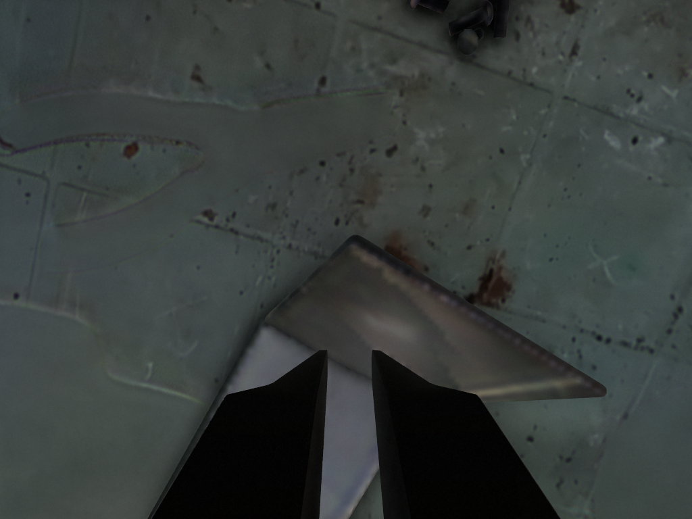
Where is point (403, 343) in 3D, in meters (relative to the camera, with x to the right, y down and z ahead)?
(0.020, 0.029, 0.134)

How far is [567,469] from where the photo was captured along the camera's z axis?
7.80 inches

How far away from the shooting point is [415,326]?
0.121 metres

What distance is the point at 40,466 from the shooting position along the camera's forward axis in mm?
183

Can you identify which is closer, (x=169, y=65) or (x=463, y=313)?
(x=463, y=313)

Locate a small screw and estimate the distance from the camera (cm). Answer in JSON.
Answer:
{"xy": [470, 19], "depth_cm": 14.9}

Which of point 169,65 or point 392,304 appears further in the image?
point 169,65

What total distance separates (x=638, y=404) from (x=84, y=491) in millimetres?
278

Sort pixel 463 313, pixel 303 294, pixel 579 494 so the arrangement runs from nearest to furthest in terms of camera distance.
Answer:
pixel 463 313
pixel 303 294
pixel 579 494

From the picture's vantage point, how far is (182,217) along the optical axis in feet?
0.541

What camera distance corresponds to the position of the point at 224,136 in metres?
0.159

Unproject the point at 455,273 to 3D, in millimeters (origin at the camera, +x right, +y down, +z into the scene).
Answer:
(50, 6, 175)

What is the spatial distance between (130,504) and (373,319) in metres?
0.166

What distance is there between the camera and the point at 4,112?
154 millimetres

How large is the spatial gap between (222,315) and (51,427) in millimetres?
98

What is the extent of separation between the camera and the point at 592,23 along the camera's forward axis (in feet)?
0.515

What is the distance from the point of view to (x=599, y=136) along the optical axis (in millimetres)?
166

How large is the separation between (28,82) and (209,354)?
0.133m
